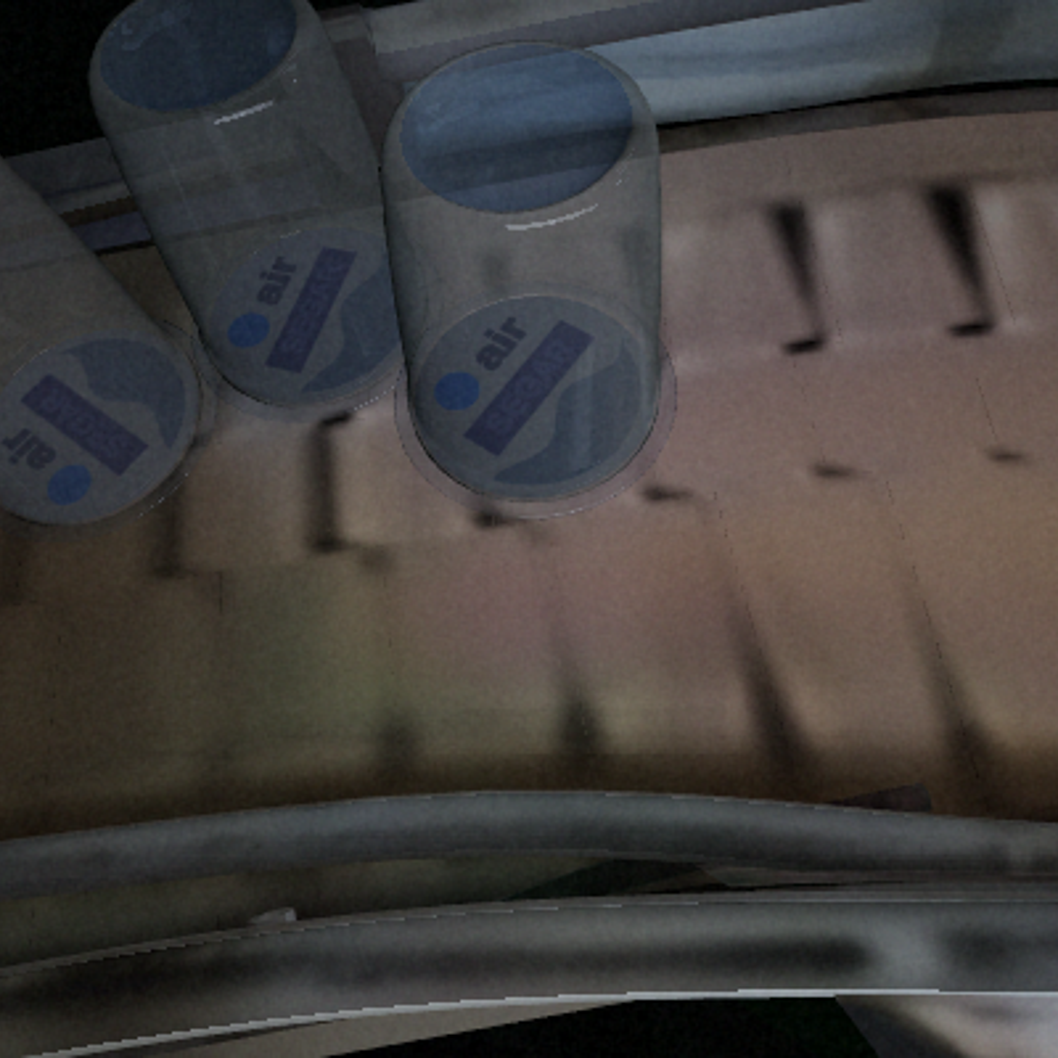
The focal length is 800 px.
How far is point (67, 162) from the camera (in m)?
0.244
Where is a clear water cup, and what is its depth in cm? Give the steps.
Pixel: (506, 374)
Opposite edges: (511, 39), (543, 520)
Span in the image = sqrt((543 - 511)**2 + (520 - 39)**2) = 482 px
Physical span ~ 10.2 cm
Depth = focal length * physical span / span in the image = 800 * 10.2 / 482 = 16.9 cm
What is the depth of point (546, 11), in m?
0.205
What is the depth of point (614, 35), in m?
0.211
